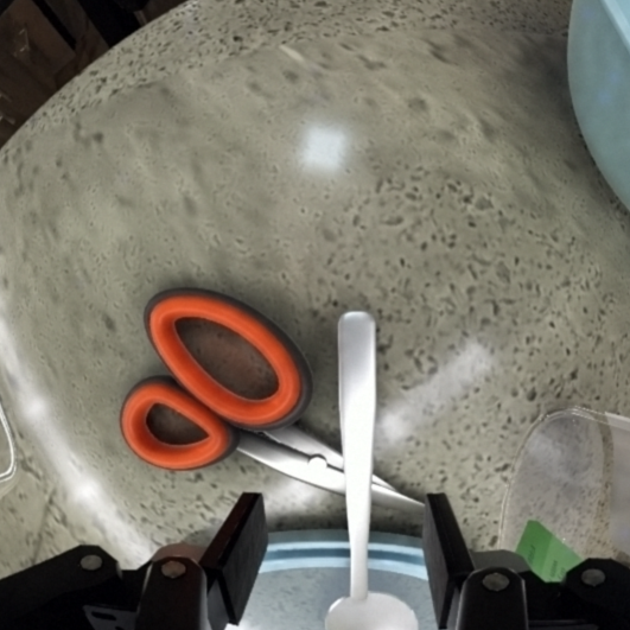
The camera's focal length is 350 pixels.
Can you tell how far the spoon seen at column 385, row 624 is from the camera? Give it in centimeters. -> 12.3 cm
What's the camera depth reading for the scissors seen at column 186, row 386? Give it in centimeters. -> 11.6 cm
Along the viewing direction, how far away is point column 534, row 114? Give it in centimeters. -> 12.6 cm
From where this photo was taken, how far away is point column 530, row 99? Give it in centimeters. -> 12.5 cm
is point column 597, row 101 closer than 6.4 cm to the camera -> no
